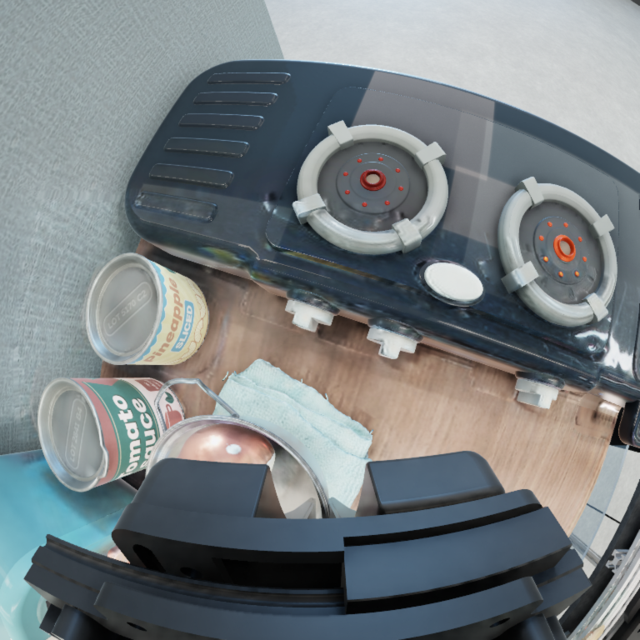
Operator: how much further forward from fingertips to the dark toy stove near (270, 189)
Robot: 79mm from the fingertips.
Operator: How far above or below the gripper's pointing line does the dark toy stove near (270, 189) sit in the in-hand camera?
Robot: Offset is 146mm up.
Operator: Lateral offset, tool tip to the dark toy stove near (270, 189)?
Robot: Just about 28mm to the left.
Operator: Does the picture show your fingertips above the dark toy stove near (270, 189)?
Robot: No.
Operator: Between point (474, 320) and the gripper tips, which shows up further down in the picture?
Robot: The gripper tips are further down in the picture.
